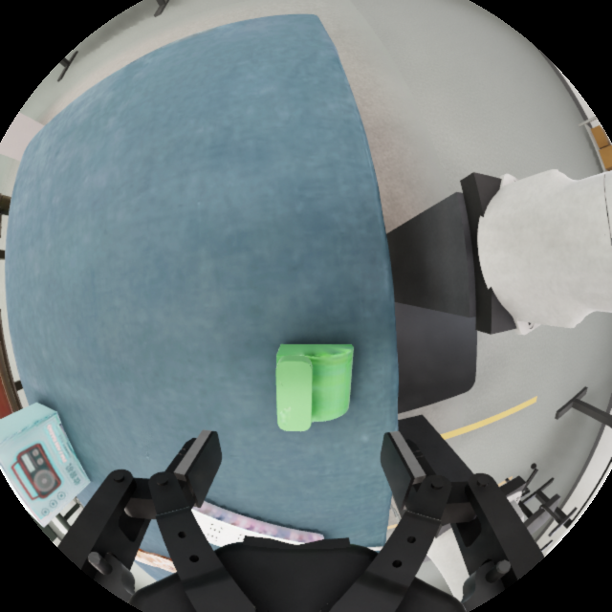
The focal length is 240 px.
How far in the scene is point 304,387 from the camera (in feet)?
0.56

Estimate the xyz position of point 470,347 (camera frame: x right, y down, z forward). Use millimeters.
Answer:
(665, 168, 795)

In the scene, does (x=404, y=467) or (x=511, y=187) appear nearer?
(x=404, y=467)

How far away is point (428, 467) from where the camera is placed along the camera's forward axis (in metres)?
0.08

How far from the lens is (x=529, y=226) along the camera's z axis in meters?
0.13

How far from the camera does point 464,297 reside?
8.93 inches

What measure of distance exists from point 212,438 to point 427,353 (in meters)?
0.86

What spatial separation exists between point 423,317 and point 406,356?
5.87 inches

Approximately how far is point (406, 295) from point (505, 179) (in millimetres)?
256

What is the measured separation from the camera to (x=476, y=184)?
0.590ft

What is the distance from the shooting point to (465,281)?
0.22 m

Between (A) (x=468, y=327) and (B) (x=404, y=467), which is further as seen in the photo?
(A) (x=468, y=327)

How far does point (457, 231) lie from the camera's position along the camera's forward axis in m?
0.22

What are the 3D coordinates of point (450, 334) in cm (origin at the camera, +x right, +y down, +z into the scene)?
(55.0, 10.7, 78.9)

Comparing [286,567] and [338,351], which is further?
[338,351]

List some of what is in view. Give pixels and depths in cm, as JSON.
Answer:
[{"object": "green toy block", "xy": [322, 377], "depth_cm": 18.6}]

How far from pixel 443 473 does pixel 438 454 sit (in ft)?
0.22

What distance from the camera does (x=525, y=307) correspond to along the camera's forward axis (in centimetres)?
16.3
